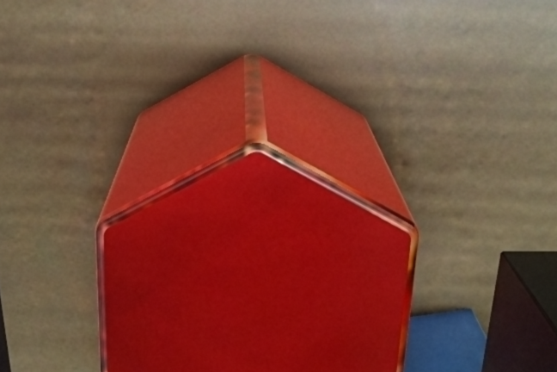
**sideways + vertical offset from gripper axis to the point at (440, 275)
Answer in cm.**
right: 3.5 cm, down: 1.8 cm

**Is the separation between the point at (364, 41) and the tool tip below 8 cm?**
yes

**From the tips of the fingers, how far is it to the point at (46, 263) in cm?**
6.0 cm

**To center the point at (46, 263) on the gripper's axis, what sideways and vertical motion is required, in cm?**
left: 3.4 cm, down: 1.6 cm

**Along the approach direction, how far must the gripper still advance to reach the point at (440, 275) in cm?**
4.6 cm

